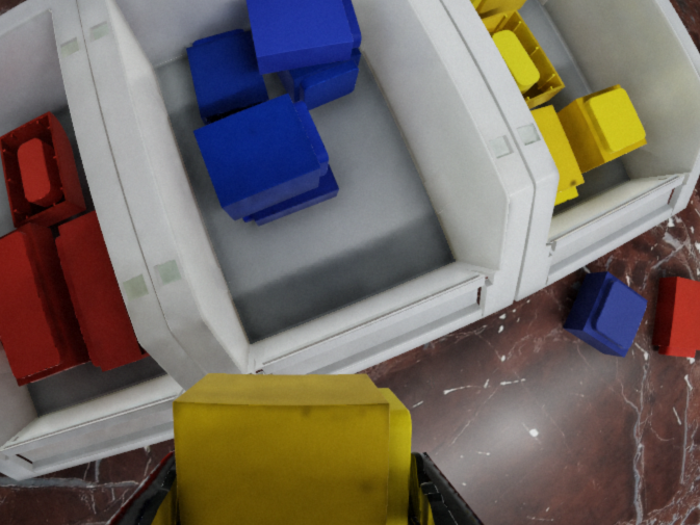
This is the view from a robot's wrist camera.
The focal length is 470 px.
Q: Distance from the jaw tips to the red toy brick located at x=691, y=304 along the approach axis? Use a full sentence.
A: Along the gripper's pointing direction, the red toy brick located at x=691, y=304 lies ahead of the fingertips by 100 millimeters.
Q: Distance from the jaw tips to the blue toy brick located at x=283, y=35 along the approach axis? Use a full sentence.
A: Along the gripper's pointing direction, the blue toy brick located at x=283, y=35 lies ahead of the fingertips by 126 millimeters.
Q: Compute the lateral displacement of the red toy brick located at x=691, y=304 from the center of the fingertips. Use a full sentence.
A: I need to move sideways to line up with the red toy brick located at x=691, y=304, and the move is 214 millimeters right.
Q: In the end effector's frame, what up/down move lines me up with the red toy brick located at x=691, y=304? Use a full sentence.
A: The up/down move of the end effector in its own frame that lines it up with the red toy brick located at x=691, y=304 is 30 millimeters down.
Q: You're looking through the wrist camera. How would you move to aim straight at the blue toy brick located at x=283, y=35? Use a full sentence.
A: Lining up the fingers on the blue toy brick located at x=283, y=35 means moving them 7 millimeters left and 87 millimeters up.
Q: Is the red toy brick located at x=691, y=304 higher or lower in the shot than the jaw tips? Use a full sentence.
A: The red toy brick located at x=691, y=304 is higher in the shot.
